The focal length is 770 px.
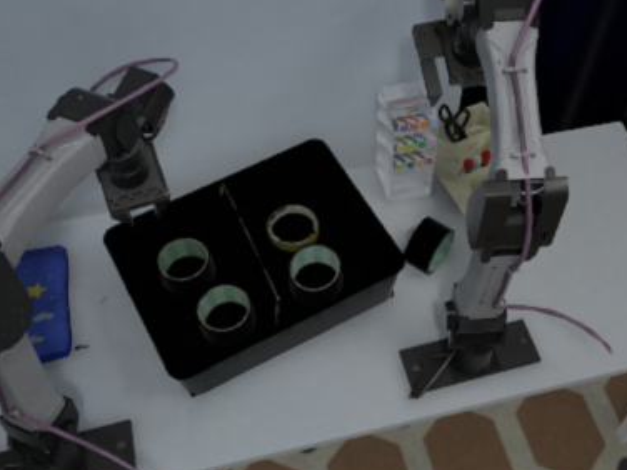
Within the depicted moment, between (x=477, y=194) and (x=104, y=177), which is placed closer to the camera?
(x=477, y=194)

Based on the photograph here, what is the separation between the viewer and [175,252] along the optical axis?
129.5cm

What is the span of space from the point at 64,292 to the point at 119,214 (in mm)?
269

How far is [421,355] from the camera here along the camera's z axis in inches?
46.78

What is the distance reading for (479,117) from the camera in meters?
1.359

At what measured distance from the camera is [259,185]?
4.403 ft

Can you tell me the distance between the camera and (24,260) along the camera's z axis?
1.312 metres

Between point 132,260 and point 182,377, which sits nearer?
point 182,377

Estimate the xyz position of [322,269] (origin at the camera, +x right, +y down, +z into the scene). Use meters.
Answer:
(0.016, 0.057, 1.283)

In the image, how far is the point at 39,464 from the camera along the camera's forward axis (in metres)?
1.060

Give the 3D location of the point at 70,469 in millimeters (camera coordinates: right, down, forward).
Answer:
(-334, 324, 1099)

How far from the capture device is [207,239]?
1.331 m

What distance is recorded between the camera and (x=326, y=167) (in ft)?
4.404

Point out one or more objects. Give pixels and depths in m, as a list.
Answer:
- black tape roll (194, 245): 1.283 m
- yellow tape roll (300, 210): 1.341 m

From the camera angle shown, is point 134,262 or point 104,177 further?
point 134,262

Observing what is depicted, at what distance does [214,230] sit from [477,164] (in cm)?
46.6

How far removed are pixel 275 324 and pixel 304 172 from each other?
299 mm

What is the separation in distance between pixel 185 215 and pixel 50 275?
23.6cm
